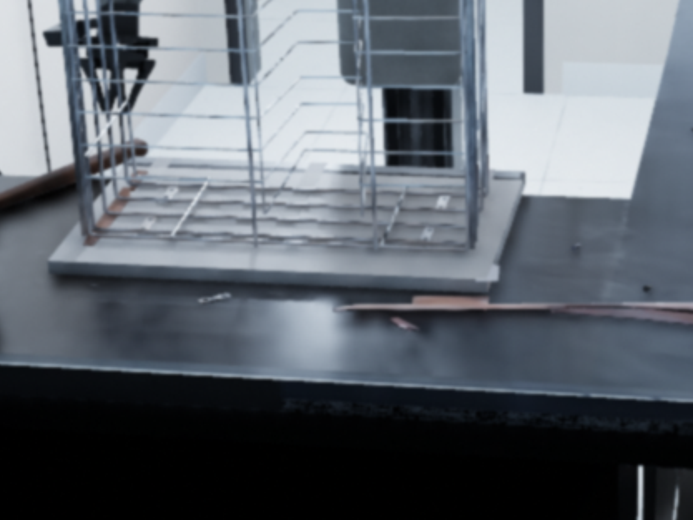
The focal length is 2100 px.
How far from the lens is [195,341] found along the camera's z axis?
234.8 cm

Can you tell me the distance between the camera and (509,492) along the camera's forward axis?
2184 millimetres

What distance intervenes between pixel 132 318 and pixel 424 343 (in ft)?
1.133

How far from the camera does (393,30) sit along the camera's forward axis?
2.834m

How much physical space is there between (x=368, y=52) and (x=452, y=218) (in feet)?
0.938

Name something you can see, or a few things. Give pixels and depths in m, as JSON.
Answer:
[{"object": "hammer", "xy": [0, 198], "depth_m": 2.714}, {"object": "wire rack", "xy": [233, 206], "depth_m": 2.655}]

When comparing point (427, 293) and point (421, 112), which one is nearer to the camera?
point (427, 293)

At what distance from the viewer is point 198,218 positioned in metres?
2.619

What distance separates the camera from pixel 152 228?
2.602 m

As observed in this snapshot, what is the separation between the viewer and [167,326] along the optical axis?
2386 mm

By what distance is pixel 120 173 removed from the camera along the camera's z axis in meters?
2.776

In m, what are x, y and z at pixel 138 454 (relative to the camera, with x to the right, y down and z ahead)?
(-0.223, 0.209, 2.260)

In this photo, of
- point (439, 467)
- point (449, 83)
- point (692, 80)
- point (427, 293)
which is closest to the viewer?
point (439, 467)

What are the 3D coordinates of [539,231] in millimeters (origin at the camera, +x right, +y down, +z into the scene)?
(238, -35, 2586)

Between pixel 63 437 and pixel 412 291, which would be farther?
pixel 412 291

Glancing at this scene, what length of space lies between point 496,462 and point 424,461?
0.076m

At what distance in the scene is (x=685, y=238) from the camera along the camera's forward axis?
254.8cm

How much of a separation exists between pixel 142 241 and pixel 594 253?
55.0cm
